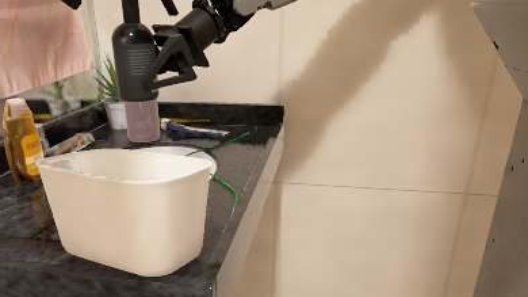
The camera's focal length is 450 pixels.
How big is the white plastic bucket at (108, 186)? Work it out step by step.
True size ≈ 17.2 cm
Edge pixels: (48, 202), (204, 220)
Size in the image = √((204 - 48)² + (220 - 202)²) = 157 px
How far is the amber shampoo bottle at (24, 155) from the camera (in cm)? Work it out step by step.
True size ≈ 11.1 cm
Edge pixels: (17, 118), (30, 183)
Size in the image = √((30 - 17)² + (183 - 118)²) = 66 px
Distance from the camera = focal length × true size / size in the image = 450 × 11.1 / 66 = 75.7 cm
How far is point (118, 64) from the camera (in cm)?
63.8
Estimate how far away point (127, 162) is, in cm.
58.4
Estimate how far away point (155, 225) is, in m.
0.452
